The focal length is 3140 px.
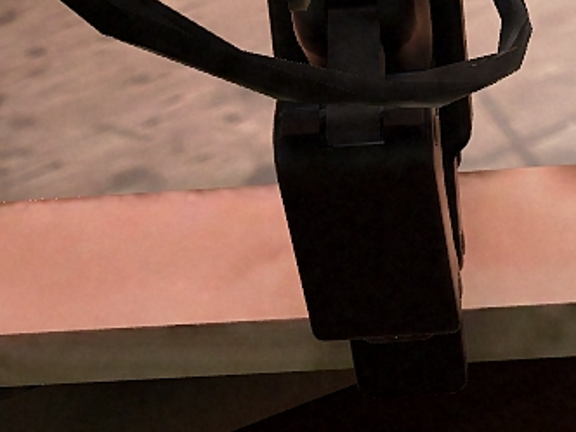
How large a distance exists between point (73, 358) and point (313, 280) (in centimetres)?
10.0

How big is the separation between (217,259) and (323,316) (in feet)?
0.273

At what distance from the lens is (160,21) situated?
41.7 centimetres

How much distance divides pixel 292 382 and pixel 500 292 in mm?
69

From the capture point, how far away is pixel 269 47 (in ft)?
2.345

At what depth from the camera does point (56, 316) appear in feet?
2.099

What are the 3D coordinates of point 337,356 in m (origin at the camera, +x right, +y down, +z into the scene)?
(0.010, 0.029, 0.639)

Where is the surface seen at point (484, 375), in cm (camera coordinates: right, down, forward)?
(4.3, 3.5, 68.7)

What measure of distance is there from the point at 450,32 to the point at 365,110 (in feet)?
0.143

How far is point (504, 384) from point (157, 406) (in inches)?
3.03

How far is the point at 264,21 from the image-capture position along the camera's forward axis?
0.721 meters

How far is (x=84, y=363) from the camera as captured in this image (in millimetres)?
643

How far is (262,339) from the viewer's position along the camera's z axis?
636 mm

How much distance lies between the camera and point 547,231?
64.0 centimetres

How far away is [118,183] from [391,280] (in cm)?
14.6

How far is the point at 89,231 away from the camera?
656mm

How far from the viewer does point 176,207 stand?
658 mm

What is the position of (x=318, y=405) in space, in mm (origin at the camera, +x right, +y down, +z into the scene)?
(7, 41, 686)
